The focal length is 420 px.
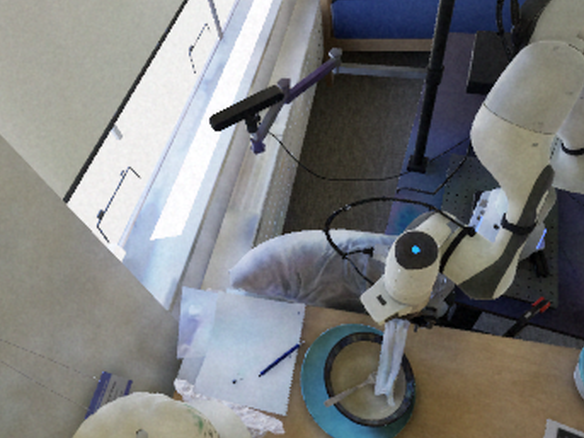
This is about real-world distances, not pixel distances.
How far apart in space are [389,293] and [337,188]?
4.987ft

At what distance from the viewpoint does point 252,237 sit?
4.792 ft

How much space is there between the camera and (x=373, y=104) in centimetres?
261.6

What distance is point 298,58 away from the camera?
197.4 cm

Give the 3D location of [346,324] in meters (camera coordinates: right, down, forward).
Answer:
(0.135, 0.264, 1.106)

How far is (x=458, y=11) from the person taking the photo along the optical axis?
215.9 centimetres

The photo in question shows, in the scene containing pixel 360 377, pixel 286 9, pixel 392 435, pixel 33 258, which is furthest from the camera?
pixel 286 9

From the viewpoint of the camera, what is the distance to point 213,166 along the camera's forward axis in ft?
4.768

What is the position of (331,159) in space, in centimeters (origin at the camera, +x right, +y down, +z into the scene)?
(22.1, -35.3, 241.9)

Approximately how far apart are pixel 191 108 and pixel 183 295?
79.6 centimetres

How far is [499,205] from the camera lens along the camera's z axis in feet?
3.439

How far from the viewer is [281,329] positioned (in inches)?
43.83

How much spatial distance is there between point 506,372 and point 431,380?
6.66 inches

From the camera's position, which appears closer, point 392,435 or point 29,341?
point 29,341

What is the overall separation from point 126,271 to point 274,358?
424 mm

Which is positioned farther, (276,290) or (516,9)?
(276,290)

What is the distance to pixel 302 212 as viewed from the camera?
7.369ft
